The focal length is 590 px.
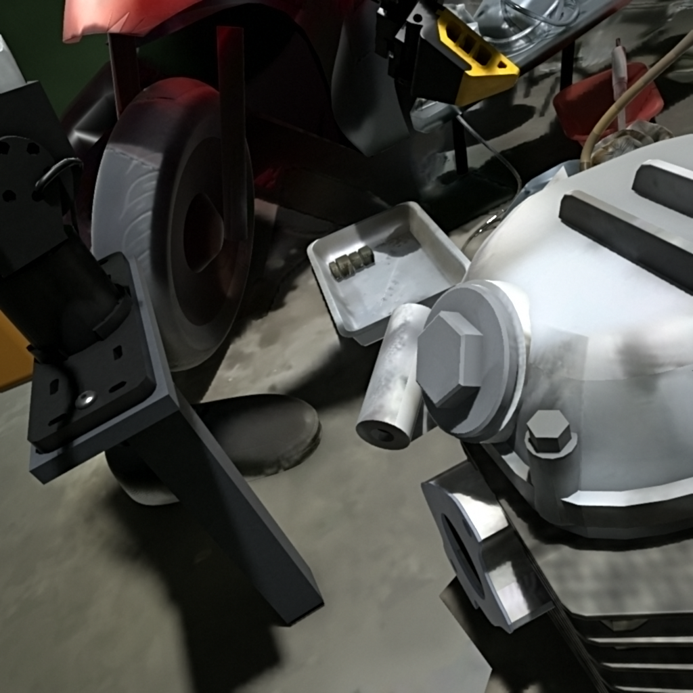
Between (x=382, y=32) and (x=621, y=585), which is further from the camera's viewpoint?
(x=382, y=32)

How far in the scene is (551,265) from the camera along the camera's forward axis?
0.495ft

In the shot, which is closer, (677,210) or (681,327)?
(681,327)

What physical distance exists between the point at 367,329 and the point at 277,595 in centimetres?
39.4

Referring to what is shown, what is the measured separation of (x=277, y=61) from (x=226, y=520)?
2.674 feet

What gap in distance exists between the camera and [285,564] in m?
0.541

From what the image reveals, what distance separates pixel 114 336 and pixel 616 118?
1.123 metres

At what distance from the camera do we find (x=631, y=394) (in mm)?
123

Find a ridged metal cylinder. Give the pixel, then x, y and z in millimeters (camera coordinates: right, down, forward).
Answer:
(356,258), at (18, -154, 1029)

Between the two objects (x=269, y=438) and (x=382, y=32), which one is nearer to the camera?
(x=382, y=32)

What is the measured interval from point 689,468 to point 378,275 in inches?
35.61

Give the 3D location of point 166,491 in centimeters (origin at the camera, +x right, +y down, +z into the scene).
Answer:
(-23.3, 18.8, 75.9)

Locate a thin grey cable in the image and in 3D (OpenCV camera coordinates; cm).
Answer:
(461, 120), at (17.0, -33.2, 86.3)

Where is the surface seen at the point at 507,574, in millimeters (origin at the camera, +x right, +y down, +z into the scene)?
(46, 65, 167)

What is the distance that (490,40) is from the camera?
825mm

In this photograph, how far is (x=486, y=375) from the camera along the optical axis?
14.2 cm

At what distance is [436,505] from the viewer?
0.199m

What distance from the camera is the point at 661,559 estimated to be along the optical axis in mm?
133

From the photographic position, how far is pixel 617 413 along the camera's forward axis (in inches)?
4.89

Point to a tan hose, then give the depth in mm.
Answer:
(604, 122), 625 mm
